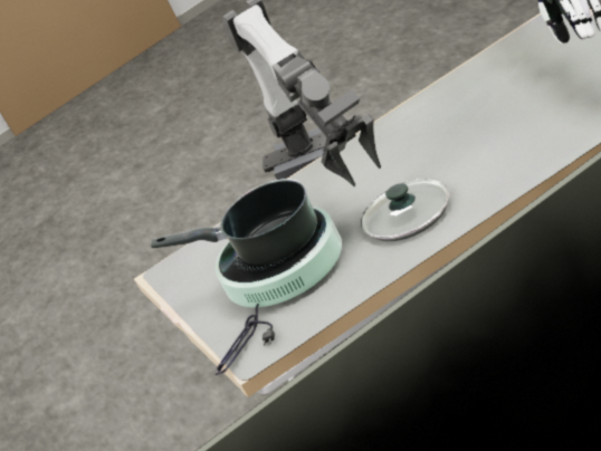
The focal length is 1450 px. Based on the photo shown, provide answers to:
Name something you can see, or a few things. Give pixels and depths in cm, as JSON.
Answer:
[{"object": "clear glass pot lid", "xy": [398, 203], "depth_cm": 304.2}, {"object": "green electric stove", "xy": [238, 278], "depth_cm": 301.0}, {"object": "black pot", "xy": [272, 233], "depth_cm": 294.4}, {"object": "black power cord", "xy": [267, 334], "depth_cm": 290.5}]

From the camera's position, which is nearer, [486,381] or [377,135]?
[486,381]

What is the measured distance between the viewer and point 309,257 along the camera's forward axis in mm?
2967

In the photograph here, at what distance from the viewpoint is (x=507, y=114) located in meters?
3.23

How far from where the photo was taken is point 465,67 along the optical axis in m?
3.49

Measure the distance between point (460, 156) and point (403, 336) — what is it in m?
1.28

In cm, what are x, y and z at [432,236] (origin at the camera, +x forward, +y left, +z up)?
(297.1, -27.0, -2.2)

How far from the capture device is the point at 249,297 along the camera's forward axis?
2994mm

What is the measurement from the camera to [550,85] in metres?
3.26

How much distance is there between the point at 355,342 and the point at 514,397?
0.976 feet

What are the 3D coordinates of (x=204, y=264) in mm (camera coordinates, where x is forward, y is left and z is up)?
(3260, 214, -86)

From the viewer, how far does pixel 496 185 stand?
3.02 meters

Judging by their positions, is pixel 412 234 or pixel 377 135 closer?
pixel 412 234

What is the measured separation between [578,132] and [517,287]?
111.8cm

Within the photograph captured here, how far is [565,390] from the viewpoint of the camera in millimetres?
2113

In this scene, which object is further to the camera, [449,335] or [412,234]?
[412,234]

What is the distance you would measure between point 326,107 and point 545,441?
3.377 ft

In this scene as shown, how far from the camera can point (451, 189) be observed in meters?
3.08
